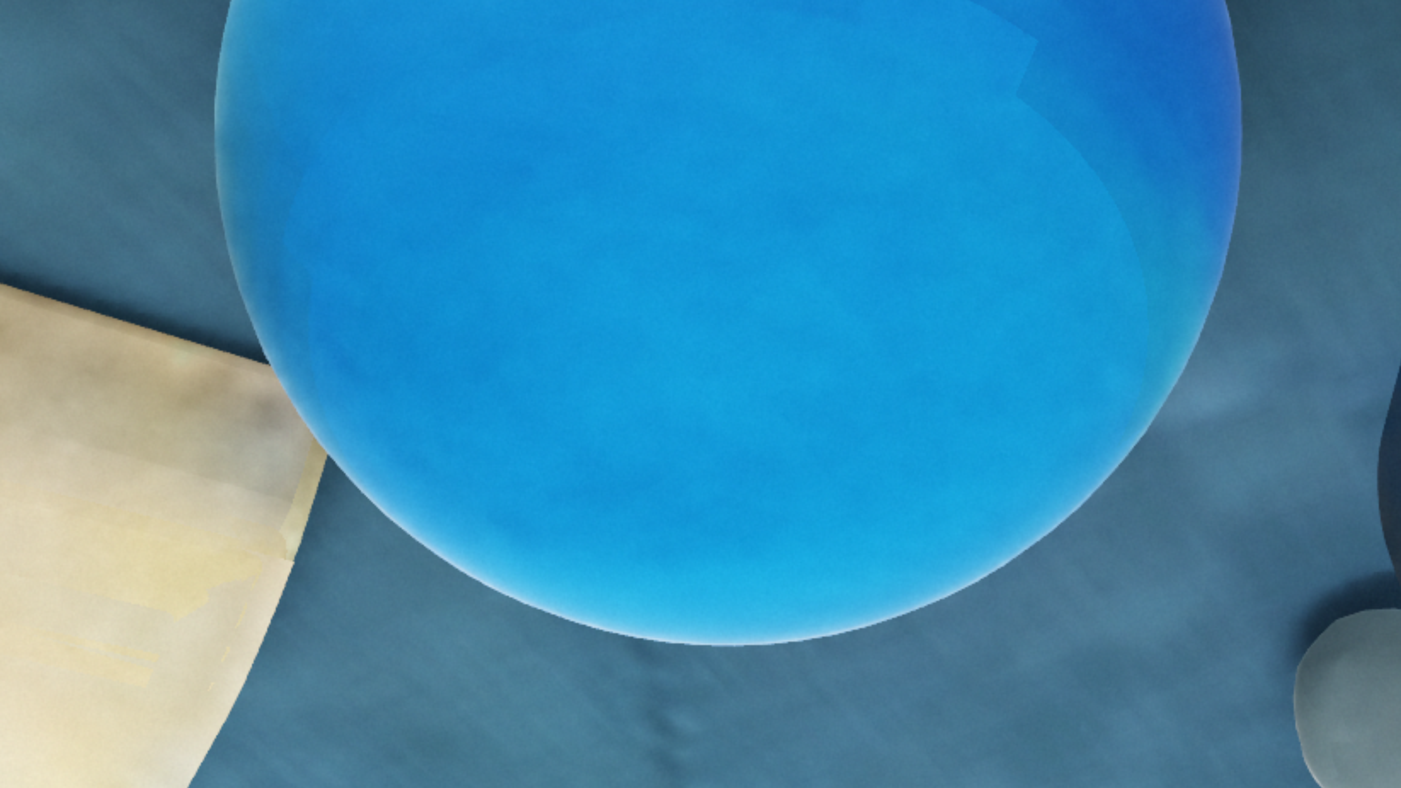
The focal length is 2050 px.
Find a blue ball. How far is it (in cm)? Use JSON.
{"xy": [746, 24], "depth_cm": 10.0}
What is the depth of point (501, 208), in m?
0.10
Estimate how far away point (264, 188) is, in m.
0.11
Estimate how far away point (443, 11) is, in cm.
10.3
